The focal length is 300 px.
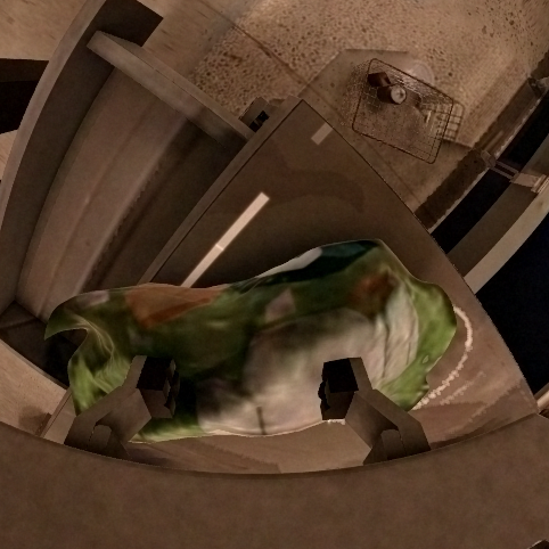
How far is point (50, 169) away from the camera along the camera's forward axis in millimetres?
296

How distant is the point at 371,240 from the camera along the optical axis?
0.392 ft

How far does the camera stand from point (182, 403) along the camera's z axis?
0.120 metres

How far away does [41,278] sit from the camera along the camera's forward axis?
1.346ft

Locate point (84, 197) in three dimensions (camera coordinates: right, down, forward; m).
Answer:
(-0.255, -0.098, 0.344)

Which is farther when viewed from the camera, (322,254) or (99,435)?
(322,254)

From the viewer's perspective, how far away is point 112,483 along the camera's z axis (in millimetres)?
52

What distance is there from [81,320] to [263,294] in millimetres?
97

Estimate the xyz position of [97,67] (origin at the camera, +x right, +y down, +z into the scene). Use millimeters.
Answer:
(-186, -213, 227)

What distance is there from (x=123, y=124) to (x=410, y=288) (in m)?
0.349

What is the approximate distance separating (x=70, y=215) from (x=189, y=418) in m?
0.372

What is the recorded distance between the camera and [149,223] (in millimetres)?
373

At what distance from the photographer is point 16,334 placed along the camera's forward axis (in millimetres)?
402

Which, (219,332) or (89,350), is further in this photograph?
(89,350)

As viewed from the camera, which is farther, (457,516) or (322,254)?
(322,254)

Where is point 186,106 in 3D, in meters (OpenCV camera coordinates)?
(-0.074, -0.141, 0.222)

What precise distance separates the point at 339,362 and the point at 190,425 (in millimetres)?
74

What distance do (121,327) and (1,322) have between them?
51.7 cm

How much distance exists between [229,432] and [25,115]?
31.5cm

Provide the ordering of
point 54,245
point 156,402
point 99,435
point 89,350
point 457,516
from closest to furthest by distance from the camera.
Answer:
point 457,516
point 99,435
point 156,402
point 89,350
point 54,245

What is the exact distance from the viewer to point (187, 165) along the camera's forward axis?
0.335 m

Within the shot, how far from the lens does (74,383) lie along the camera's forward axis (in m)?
0.147

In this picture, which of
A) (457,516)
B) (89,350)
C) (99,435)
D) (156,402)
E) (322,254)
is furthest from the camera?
(89,350)
